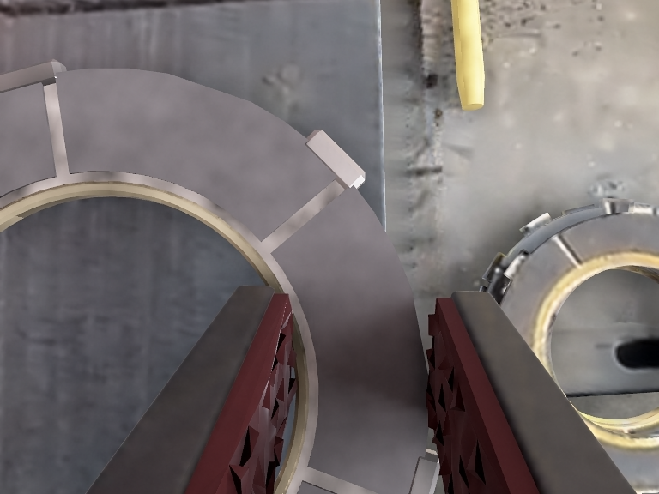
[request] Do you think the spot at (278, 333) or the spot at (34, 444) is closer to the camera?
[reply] The spot at (278, 333).
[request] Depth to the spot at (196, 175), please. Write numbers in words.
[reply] Seventy-four millimetres.
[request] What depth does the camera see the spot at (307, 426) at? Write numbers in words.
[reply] Seventy-one millimetres.
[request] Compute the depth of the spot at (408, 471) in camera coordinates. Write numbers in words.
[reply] Seventy millimetres.
